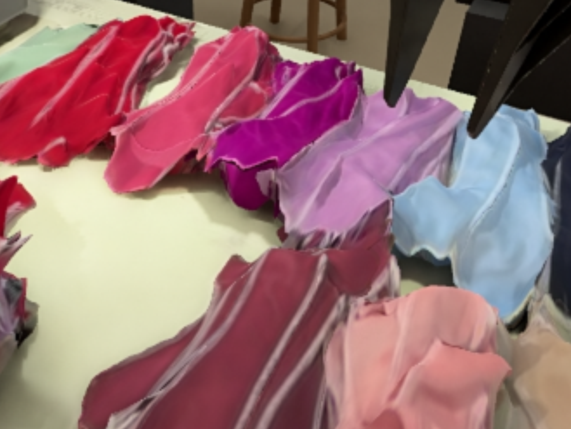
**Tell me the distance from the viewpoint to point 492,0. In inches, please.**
30.0

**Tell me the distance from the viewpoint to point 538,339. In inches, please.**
16.0

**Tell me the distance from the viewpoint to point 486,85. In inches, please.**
10.5

